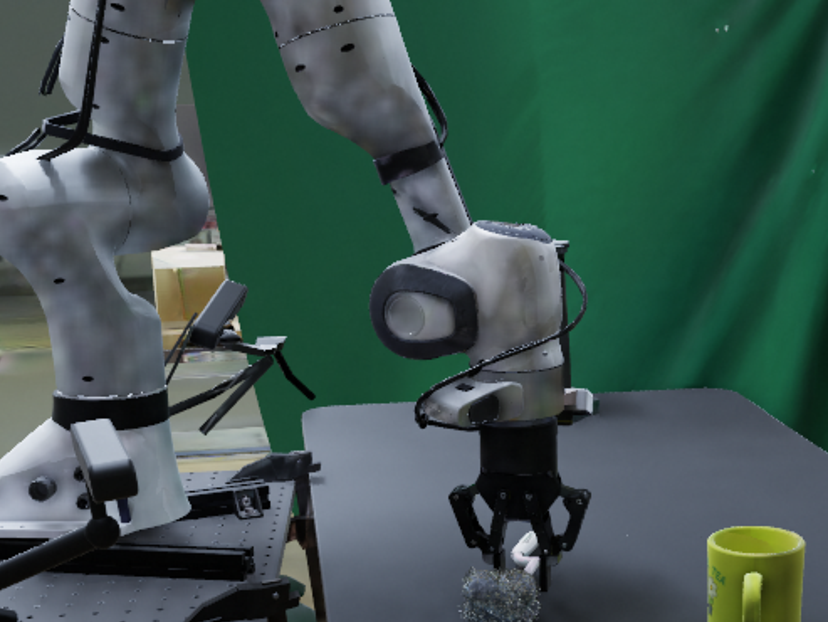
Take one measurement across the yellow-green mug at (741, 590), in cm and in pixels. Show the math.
Physical size: about 8.4 cm
Endpoints: (709, 590), (802, 590)
Size in pixels = 802 - 709 = 93 px
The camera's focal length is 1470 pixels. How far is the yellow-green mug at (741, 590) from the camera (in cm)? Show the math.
Distance = focal length * physical size / size in pixels = 1470 * 8.4 / 93 = 132.8 cm
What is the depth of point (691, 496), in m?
1.794
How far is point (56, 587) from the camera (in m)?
1.477
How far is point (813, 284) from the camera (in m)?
2.303
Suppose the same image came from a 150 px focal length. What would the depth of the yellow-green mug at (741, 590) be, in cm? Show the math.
Distance = focal length * physical size / size in pixels = 150 * 8.4 / 93 = 13.5 cm
